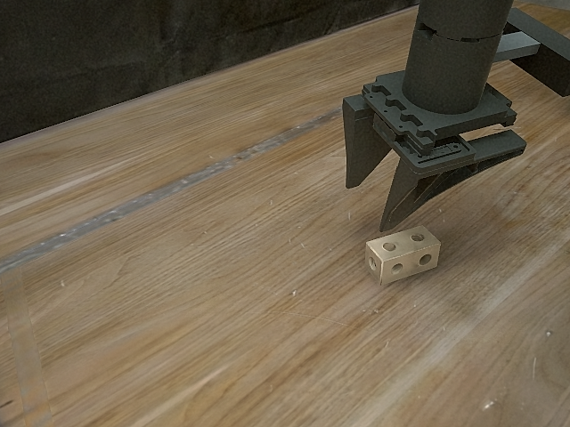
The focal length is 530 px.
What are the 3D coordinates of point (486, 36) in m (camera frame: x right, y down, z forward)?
(0.126, -0.110, 0.327)

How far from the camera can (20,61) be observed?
72.1 cm

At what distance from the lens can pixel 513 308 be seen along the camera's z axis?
1.454ft

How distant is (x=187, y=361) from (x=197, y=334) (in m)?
0.028

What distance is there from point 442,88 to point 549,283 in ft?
0.741

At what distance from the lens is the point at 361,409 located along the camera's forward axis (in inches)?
14.65

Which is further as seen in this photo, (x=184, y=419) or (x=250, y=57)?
(x=250, y=57)

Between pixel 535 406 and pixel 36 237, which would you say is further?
pixel 36 237

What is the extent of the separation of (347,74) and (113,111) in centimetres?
38.2

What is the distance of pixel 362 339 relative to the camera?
0.423 meters

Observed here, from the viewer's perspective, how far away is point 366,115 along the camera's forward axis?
1.358ft

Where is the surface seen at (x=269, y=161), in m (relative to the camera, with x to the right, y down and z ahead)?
(-0.019, -0.065, 0.660)

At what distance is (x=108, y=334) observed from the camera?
1.443ft

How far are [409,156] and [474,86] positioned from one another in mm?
63

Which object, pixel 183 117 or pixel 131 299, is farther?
pixel 183 117

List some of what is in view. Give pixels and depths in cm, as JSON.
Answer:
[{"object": "wooden block", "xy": [385, 261], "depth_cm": 45.5}]

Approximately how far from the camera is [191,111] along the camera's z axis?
2.589 feet

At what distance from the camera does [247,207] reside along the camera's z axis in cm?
58.0
